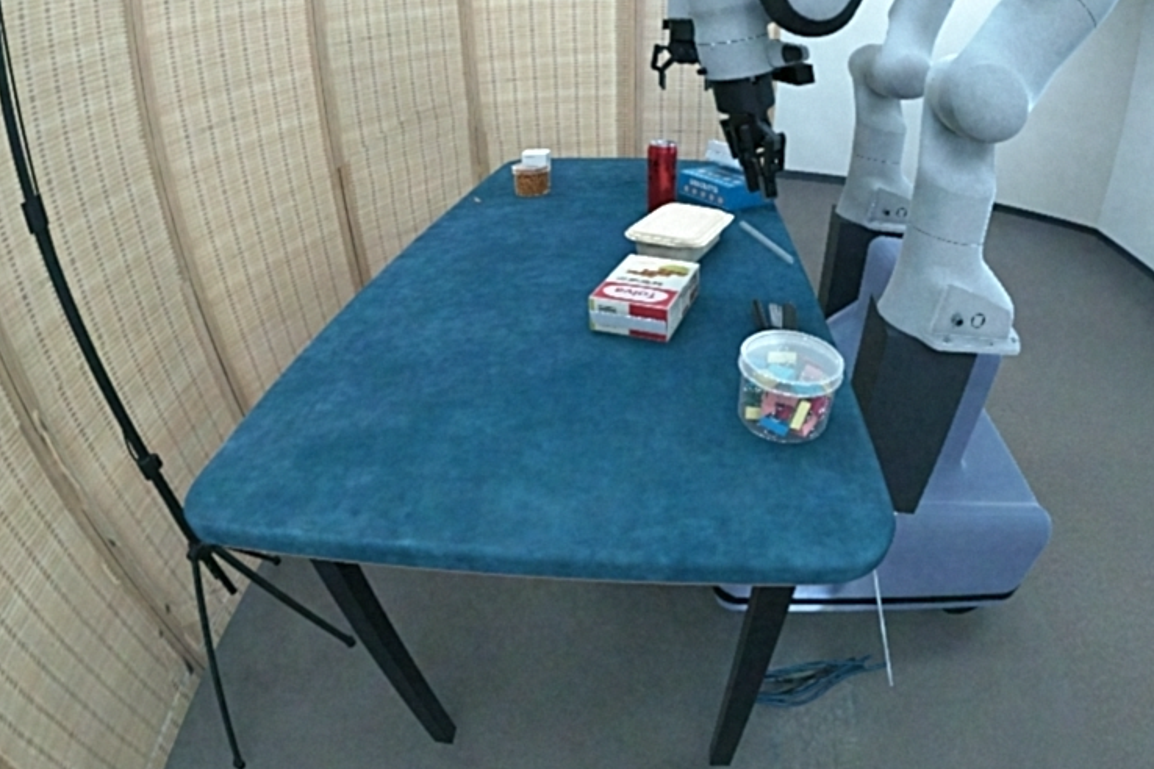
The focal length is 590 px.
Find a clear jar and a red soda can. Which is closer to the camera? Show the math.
Clear jar: pixel (759, 418), depth ≈ 55.3 cm
Red soda can: pixel (659, 185), depth ≈ 101.7 cm
Depths: 55.3 < 101.7
Answer: clear jar
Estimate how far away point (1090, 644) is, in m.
1.148
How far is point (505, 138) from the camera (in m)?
1.670
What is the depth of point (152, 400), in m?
0.918
